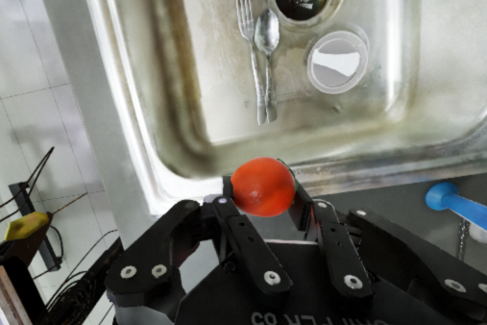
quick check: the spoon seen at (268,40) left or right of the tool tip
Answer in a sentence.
To grasp the spoon seen at (268,40), the jaws have to slide right.
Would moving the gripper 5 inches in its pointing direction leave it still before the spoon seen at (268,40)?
Yes.
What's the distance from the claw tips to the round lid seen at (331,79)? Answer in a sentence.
The round lid seen at (331,79) sits 10.7 inches from the gripper's fingertips.
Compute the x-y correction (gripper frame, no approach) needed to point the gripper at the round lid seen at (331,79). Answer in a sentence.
It's 5.7 inches to the right and 3.5 inches up in the gripper's frame.
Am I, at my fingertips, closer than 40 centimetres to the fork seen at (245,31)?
Yes.
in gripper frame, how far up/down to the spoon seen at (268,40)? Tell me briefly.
It's 5.7 inches up in the gripper's frame.
